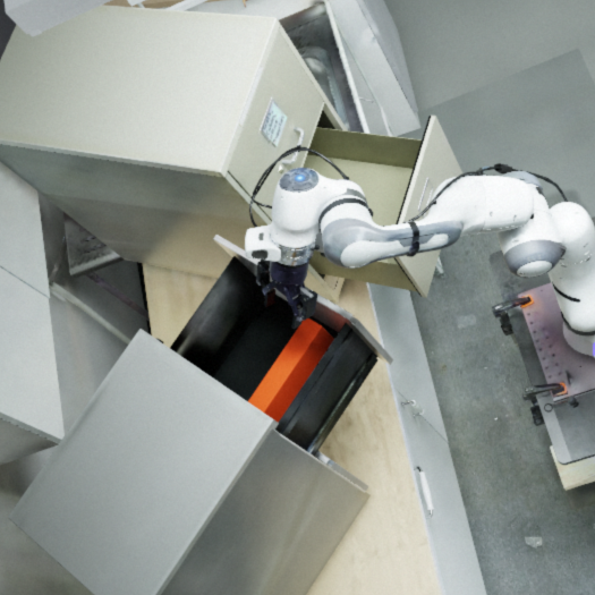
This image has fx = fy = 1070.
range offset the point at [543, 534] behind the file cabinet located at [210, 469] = 1.27 m
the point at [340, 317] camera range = 2.19 m
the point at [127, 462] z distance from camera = 2.16 m
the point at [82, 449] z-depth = 2.20 m
